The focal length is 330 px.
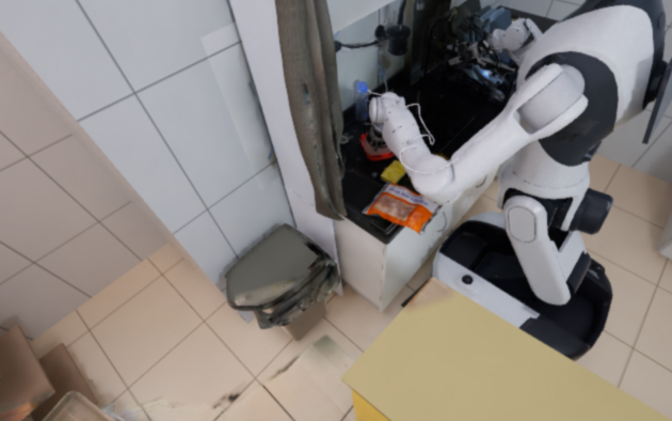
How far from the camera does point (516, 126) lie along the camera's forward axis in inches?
28.20

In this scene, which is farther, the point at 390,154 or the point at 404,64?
the point at 404,64

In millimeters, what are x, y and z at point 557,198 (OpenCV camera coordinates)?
(680, -37, 985)

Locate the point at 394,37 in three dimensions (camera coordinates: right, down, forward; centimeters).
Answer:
(22.3, -64.7, 127.4)

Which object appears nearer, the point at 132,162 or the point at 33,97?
the point at 132,162

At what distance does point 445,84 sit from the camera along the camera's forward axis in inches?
63.38

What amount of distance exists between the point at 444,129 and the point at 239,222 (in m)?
0.961

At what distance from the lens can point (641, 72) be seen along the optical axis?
0.696 meters

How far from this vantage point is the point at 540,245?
110.4 cm

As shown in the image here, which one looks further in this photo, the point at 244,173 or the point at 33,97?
the point at 33,97

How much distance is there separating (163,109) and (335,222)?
69.5 cm

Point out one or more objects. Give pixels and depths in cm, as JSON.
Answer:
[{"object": "gray towel", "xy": [312, 106], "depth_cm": 80.9}, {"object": "grey bin", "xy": [292, 302], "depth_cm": 125.1}]

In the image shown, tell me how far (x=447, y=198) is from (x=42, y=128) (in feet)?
5.220

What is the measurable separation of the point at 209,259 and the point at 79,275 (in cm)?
103.0

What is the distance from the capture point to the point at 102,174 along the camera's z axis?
1.661 metres

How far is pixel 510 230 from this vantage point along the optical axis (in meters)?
1.154

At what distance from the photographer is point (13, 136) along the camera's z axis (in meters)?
1.356

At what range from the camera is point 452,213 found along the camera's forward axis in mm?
1683
